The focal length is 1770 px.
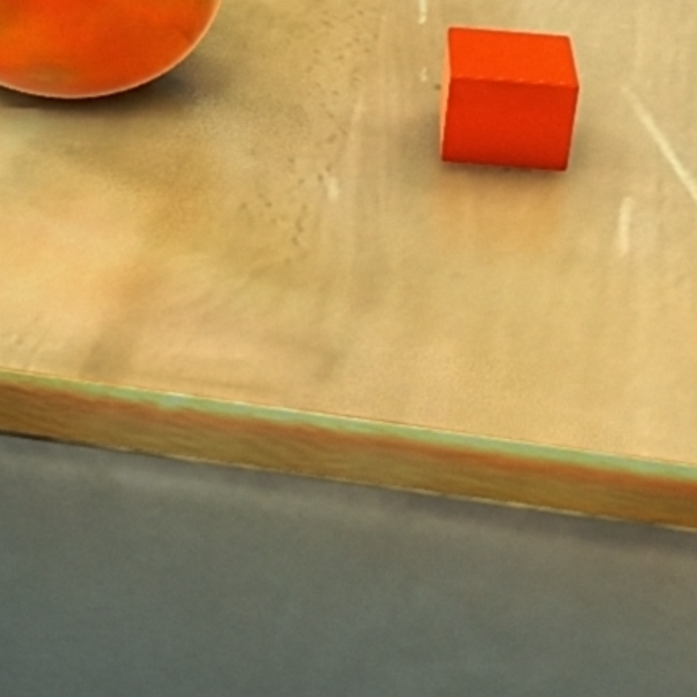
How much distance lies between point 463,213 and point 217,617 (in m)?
0.13

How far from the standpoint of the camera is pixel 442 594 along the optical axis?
42.9cm

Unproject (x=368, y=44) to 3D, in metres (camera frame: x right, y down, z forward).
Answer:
(0.006, -0.098, 0.567)

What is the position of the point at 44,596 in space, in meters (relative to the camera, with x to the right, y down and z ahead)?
(-0.076, 0.062, 0.447)

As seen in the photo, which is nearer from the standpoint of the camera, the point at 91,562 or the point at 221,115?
the point at 91,562

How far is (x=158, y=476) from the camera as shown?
420mm

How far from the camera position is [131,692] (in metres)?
0.46

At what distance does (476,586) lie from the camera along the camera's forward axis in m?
0.43

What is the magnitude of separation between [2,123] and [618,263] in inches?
7.08

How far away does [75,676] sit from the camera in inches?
18.15

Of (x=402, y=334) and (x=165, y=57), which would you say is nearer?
(x=402, y=334)

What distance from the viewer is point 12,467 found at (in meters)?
0.42

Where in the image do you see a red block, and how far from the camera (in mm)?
[505,123], 495 mm

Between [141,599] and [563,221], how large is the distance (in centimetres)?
15.1

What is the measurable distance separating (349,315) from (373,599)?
0.227ft

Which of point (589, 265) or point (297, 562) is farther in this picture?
point (589, 265)

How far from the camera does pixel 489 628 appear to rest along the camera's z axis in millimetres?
433

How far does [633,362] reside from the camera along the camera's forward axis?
0.43 m
